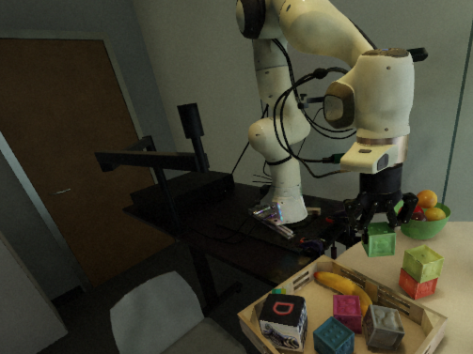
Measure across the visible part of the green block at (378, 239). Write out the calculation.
True size ≈ 7.3 cm
Edge pixels: (378, 222), (378, 256)
Size in pixels = 256 − 222 = 34 px
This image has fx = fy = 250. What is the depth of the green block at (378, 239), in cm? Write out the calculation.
Depth = focal length × true size / size in pixels = 250 × 7.3 / 34 = 53.7 cm
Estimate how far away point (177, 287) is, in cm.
128.1
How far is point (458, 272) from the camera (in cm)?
63.4
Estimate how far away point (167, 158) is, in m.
0.42
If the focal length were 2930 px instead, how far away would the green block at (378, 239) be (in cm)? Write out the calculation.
Depth = focal length × true size / size in pixels = 2930 × 7.3 / 34 = 629.1 cm
